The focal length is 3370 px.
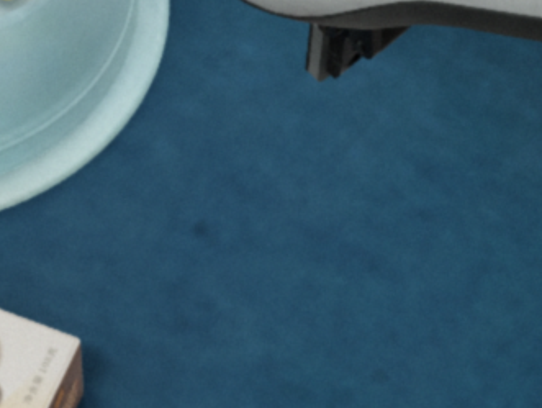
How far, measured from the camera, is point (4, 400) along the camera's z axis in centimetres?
145.7

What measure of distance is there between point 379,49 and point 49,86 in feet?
1.239

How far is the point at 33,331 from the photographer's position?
1.477 metres

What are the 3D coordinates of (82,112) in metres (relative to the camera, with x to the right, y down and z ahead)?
(-0.088, -0.043, 1.584)

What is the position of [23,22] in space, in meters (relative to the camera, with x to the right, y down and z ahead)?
(-0.111, -0.082, 1.516)

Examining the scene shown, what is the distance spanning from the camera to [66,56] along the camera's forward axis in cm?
154.6

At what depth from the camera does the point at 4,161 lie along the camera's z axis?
1565 mm

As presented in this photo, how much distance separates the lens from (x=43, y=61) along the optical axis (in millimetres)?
1537

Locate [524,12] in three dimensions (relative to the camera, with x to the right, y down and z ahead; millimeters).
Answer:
(70, -52, 925)

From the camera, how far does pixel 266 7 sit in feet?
3.235

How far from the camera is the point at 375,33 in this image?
1189mm

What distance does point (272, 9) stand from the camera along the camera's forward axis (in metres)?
0.985

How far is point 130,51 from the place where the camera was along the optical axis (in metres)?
1.612
